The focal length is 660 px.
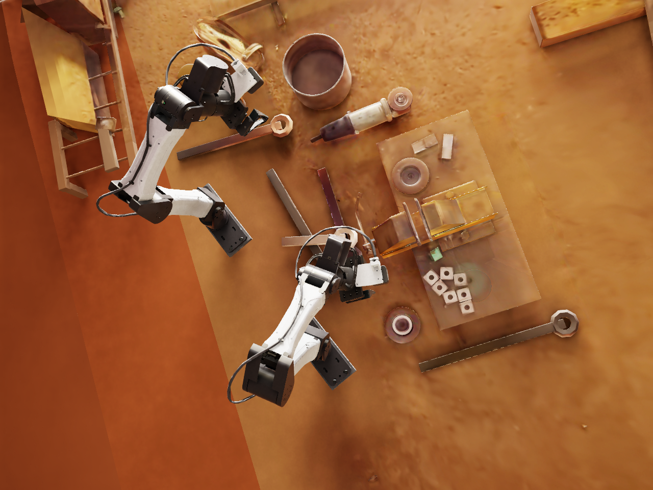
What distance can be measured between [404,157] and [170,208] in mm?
652

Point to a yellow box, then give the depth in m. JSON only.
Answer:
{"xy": [68, 99], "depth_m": 2.030}

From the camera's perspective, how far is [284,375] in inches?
51.90

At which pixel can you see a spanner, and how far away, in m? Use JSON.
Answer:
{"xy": [274, 127], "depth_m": 1.978}

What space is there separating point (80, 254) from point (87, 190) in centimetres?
20.5

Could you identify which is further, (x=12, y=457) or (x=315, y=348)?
(x=12, y=457)

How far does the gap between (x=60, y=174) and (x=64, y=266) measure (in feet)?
0.956

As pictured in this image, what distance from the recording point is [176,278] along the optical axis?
1.986 metres

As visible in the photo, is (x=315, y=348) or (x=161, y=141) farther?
(x=315, y=348)

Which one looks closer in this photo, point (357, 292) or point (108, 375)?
point (357, 292)

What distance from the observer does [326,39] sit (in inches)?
74.46

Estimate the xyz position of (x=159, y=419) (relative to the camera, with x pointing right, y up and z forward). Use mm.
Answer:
(-486, -508, 1926)

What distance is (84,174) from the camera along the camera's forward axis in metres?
2.100

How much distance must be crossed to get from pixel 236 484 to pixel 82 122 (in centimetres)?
115.9

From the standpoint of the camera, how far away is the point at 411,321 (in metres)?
1.822

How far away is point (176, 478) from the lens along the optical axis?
6.192 feet

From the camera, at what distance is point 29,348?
80.50 inches

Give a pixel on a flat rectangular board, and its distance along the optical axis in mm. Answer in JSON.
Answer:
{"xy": [486, 263], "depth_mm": 1698}

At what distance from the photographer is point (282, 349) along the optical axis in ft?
4.384

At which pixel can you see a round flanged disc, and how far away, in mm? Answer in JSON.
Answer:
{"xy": [400, 327], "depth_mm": 1825}

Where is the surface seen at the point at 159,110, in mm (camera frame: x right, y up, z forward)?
(-339, 274, 1350)

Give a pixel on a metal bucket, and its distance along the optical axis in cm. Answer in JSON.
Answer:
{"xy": [323, 75], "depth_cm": 195.1}
